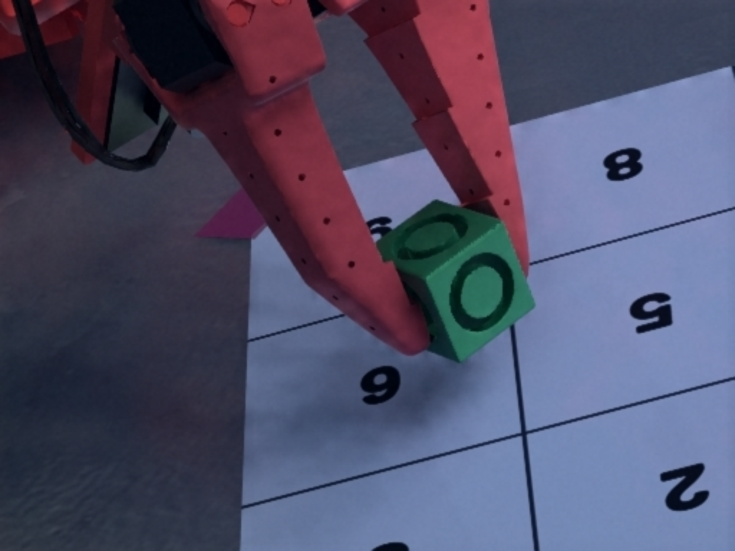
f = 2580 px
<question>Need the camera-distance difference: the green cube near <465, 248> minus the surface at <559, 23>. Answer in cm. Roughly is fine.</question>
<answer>approx. -14 cm</answer>
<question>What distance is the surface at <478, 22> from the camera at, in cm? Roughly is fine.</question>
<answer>approx. 53 cm</answer>
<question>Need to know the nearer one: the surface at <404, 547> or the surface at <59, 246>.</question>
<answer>the surface at <404, 547></answer>
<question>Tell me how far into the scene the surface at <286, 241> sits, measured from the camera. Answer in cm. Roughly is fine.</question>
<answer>approx. 51 cm</answer>
